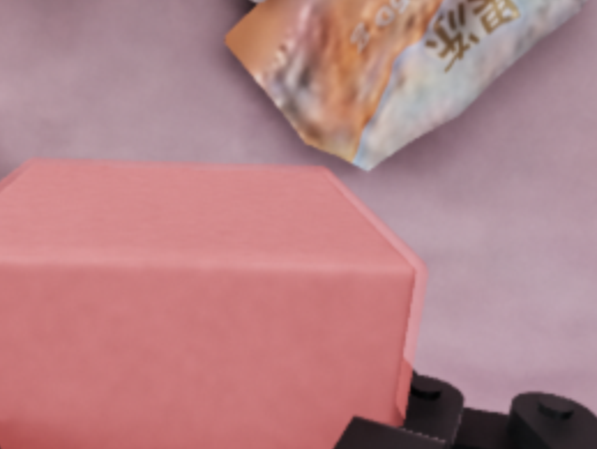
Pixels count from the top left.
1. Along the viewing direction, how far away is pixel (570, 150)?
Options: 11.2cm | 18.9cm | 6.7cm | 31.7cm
31.7cm
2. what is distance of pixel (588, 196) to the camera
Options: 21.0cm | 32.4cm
32.4cm
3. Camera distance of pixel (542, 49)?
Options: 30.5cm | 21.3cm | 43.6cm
30.5cm
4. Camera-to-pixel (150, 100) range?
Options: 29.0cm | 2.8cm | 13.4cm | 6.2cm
29.0cm
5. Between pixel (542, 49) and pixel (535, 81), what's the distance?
1.2cm
